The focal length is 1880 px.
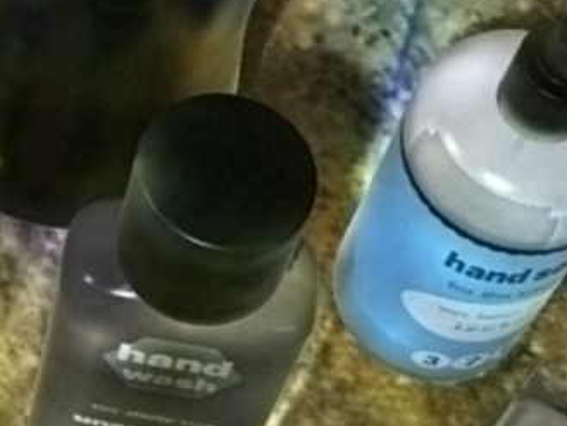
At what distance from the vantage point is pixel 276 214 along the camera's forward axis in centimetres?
44.4

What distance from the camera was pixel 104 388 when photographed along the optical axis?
0.520 m

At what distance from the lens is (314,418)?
613 mm

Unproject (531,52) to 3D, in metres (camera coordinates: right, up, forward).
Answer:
(0.067, 0.044, 0.515)

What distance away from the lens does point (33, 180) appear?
596 millimetres

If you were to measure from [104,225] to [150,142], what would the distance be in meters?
0.047

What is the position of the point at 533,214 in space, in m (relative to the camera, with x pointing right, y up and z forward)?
(0.069, 0.000, 0.527)

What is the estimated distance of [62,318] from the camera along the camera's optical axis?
0.494m

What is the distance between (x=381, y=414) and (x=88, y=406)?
12.3 centimetres

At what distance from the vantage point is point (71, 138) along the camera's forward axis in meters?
0.577

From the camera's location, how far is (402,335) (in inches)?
23.63

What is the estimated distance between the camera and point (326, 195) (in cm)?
65.4
